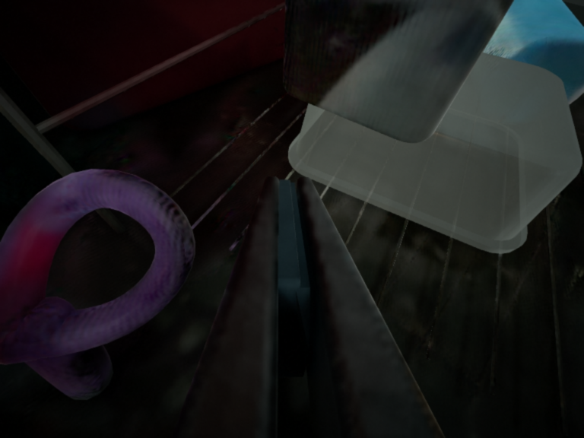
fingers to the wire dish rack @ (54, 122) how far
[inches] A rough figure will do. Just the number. 5
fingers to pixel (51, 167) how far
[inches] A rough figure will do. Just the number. 8
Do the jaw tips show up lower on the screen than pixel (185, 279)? no
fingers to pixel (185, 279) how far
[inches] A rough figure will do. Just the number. 2
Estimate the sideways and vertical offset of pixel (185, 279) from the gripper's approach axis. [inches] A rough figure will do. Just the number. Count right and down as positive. (-1, 1)
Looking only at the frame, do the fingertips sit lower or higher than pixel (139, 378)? higher
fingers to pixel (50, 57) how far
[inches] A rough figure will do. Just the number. 9
